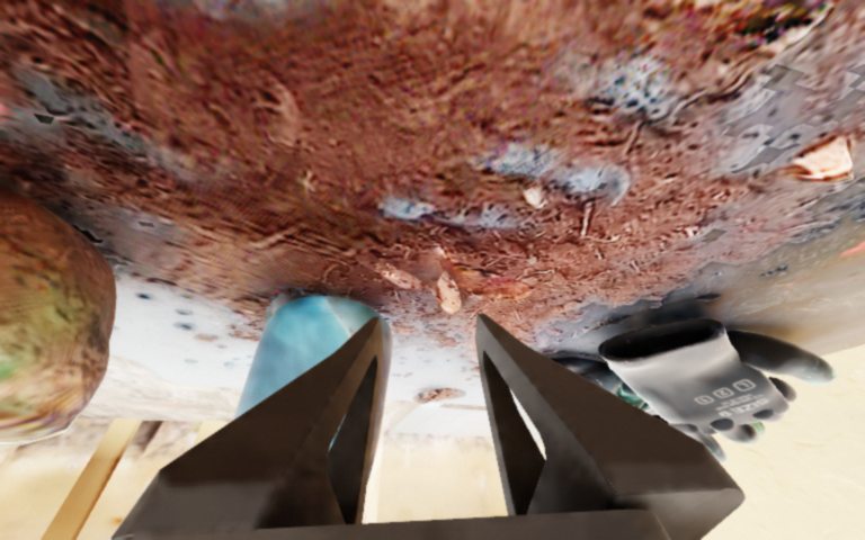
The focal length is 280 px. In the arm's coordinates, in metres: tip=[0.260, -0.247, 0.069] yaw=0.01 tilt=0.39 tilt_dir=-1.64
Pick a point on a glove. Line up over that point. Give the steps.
Glove: pixel (695, 366)
Where the gripper would land: (429, 243)
Gap right in the picture ≈ 0.195 m
Gap up in the picture ≈ -0.098 m
Picture right, in the arm's axes = (cos(yaw), sin(yaw)) = (cos(0.01), sin(0.01)) = (1.000, 0.010)
Picture up, in the arm's axes = (-sin(yaw), cos(yaw)) = (-0.010, 1.000)
Move = gap right × picture right + gap up × picture up = 0.195 × (1.000, 0.010) + (-0.098) × (-0.010, 1.000) = (0.196, -0.096) m
New position = tip + move = (0.260, -0.247) + (0.196, -0.096) = (0.456, -0.343) m
Length of the move = √(0.196² + (-0.096)²) = 0.218 m
Lined up before the move (within 0.02 m)? 0.218 ≥ 0.02, so no
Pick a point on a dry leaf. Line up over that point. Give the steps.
Dry leaf: pixel (452, 305)
Where the gripper would land: (429, 243)
Gap right in the picture ≈ 0.015 m
Gap up in the picture ≈ -0.056 m
Picture right, in the arm's axes = (cos(yaw), sin(yaw)) = (cos(0.01), sin(0.01)) = (1.000, 0.010)
Picture up, in the arm's axes = (-sin(yaw), cos(yaw)) = (-0.010, 1.000)
Move = gap right × picture right + gap up × picture up = 0.015 × (1.000, 0.010) + (-0.056) × (-0.010, 1.000) = (0.016, -0.056) m
New position = tip + move = (0.260, -0.247) + (0.016, -0.056) = (0.276, -0.303) m
Length of the move = √(0.016² + (-0.056)²) = 0.058 m
Lined up before the move (within 0.02 m)? 0.058 ≥ 0.02, so no
